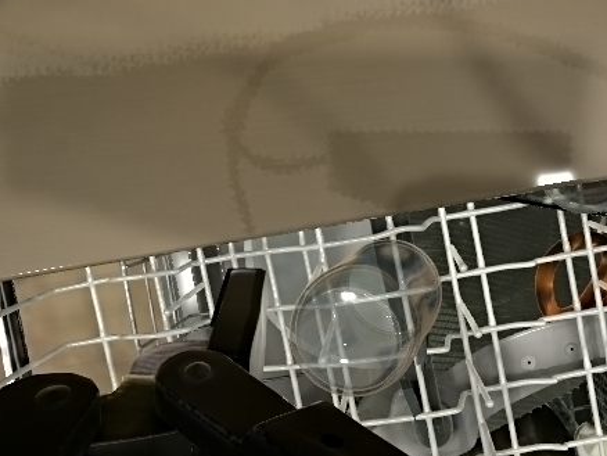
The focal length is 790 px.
the tumbler at column 385, row 327 camera depth ... 38.2 cm
pixel column 193, row 38 camera depth ... 21.7 cm
the dishwasher rack at column 502, row 373 depth (from camera) ... 53.7 cm
sensor-to-pixel column 469, row 45 distance ... 20.8 cm
pixel column 106, row 428 camera depth ... 11.1 cm
distance from camera to pixel column 466, row 197 ... 21.1 cm
depth to pixel column 531, row 126 ... 20.8 cm
depth reading for pixel column 266, row 207 ... 21.8 cm
